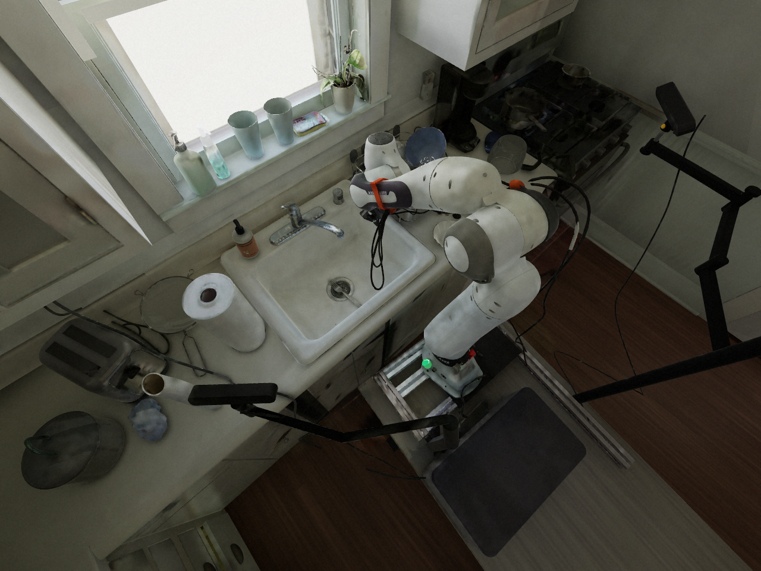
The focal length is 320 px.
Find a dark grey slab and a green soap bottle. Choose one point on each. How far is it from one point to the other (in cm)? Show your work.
Dark grey slab: at (499, 501), depth ≈ 84.6 cm
Green soap bottle: at (192, 175), depth ≈ 94.0 cm
Gap across the image ≈ 122.8 cm
Depth gap = 94.0 - 84.6 = 9.4 cm
Distance = √(gap across the image² + depth gap²) = √(122.8² + 9.4²) = 123.2 cm
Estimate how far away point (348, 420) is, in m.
1.806
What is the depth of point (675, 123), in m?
0.762
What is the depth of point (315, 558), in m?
1.519
